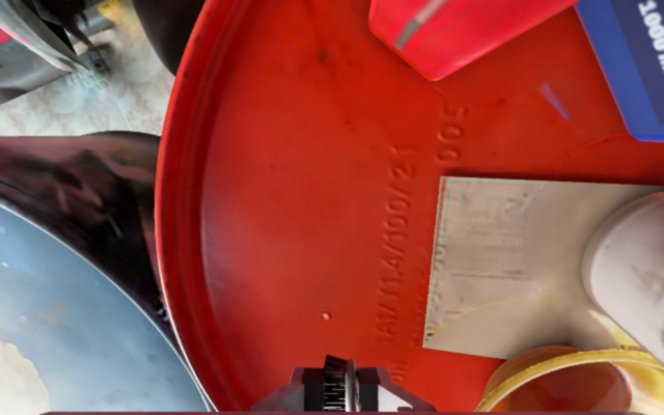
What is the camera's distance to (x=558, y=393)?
202 millimetres

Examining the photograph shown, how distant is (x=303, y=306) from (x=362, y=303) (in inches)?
1.74

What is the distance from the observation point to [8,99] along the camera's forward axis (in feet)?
1.681

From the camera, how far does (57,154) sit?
0.901ft

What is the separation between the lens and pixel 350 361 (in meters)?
0.126

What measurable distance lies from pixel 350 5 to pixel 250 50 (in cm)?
6.3

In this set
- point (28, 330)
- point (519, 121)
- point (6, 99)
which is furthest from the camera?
point (6, 99)

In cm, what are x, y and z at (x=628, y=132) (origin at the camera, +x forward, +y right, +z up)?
(16.6, 17.7, 4.5)

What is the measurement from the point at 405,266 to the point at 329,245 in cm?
5.5

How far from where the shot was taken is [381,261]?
19.6cm

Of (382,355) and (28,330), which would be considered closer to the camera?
(382,355)

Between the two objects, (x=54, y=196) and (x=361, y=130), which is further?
(x=54, y=196)

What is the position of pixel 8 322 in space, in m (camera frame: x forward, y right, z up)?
(0.250, -0.291, -0.103)

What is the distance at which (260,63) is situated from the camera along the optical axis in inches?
6.57

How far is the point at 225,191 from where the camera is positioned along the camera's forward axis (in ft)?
0.619

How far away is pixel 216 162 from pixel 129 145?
28.4 centimetres

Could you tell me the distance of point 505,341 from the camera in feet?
0.672

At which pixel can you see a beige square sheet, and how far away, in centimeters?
[520, 236], 18.3 centimeters
